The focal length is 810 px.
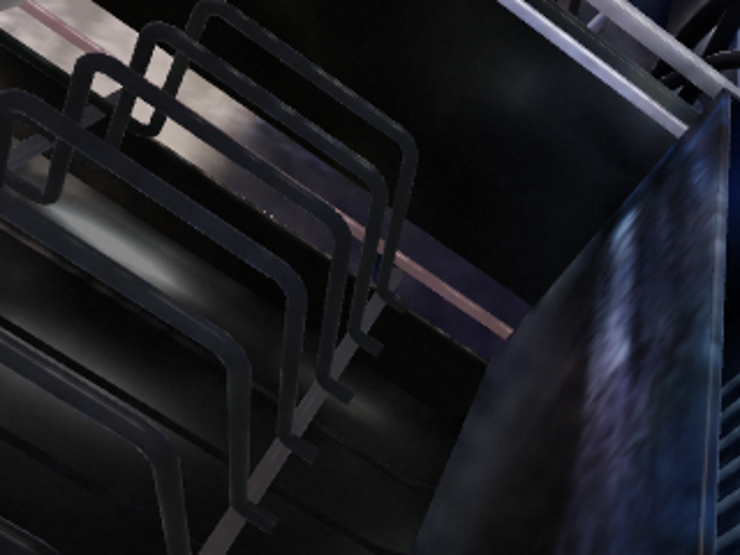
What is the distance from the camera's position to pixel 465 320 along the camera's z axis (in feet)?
1.219

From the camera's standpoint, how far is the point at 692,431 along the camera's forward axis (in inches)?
3.62

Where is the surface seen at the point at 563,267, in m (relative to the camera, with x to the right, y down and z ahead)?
(0.058, -0.003, 0.238)

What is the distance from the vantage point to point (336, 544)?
237mm

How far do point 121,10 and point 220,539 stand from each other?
15.7cm

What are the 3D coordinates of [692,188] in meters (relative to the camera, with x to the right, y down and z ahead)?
(0.065, -0.018, 0.160)

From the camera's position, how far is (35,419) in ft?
0.743

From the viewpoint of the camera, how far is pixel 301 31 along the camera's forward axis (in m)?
0.233

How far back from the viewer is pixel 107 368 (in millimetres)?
248

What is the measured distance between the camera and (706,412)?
3.65 inches

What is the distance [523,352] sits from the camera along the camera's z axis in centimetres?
21.1

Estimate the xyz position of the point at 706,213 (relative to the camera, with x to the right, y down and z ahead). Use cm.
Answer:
(6.0, -1.1, 14.1)

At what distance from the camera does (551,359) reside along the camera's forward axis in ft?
0.585

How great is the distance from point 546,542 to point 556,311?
0.101m
